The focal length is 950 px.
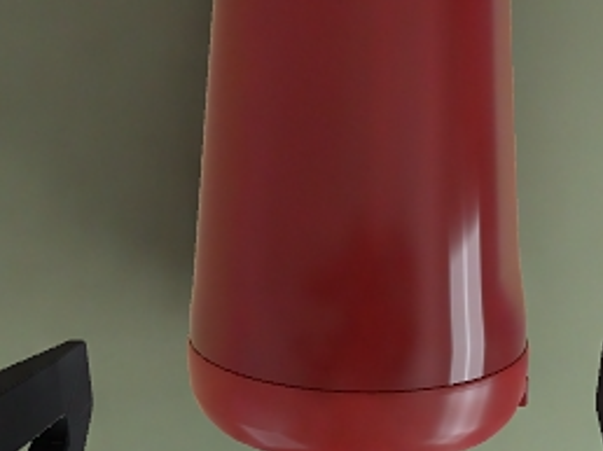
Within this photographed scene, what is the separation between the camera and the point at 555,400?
32.0 centimetres

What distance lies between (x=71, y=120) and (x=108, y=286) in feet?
0.164

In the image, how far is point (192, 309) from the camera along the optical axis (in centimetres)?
23.4

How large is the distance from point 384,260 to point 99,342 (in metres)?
0.117

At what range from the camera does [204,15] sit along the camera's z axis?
0.261 meters

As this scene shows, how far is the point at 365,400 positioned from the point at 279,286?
0.101 ft

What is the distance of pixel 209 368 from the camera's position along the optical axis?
0.222 metres

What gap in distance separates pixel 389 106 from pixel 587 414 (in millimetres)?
175

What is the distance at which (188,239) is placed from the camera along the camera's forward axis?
0.280 metres

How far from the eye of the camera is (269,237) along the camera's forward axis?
0.685ft

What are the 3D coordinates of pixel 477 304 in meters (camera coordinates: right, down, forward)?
(0.039, 0.018, 0.210)

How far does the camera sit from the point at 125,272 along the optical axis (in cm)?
27.9

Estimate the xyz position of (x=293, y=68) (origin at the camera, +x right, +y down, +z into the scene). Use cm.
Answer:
(-0.2, -3.3, 20.2)

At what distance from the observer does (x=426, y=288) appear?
0.668 feet
